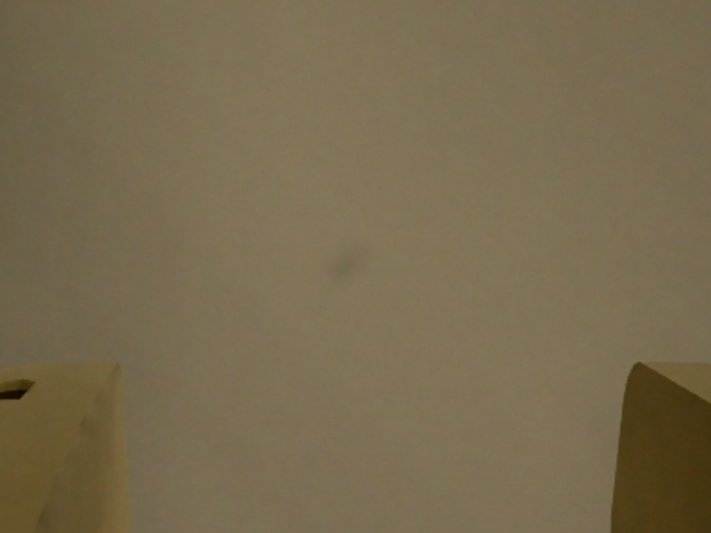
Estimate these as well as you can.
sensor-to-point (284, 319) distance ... 15 cm
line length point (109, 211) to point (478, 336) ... 4 cm
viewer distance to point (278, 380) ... 15 cm
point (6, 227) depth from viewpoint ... 15 cm
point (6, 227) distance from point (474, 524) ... 6 cm
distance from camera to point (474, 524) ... 16 cm
